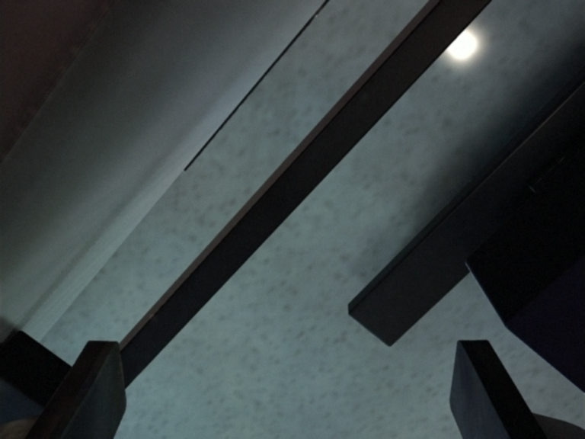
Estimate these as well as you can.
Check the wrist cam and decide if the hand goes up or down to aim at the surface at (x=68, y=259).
Up

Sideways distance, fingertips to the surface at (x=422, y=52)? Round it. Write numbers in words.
Three centimetres to the right

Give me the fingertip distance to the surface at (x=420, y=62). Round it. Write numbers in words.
Eight centimetres

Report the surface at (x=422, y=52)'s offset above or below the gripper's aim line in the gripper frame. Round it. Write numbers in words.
Eight centimetres up

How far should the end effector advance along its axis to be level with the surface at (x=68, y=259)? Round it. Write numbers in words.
One centimetre

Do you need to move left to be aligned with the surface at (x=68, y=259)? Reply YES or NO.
YES

